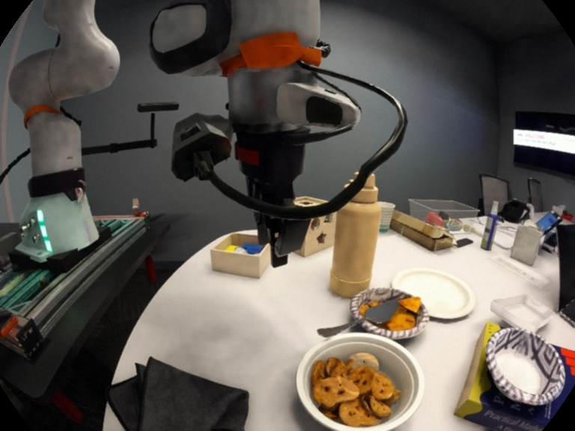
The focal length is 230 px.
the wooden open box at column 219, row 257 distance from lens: 544 millimeters
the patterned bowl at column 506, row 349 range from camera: 190 millimeters
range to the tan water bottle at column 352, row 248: 424 millimeters
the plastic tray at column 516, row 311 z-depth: 287 millimeters
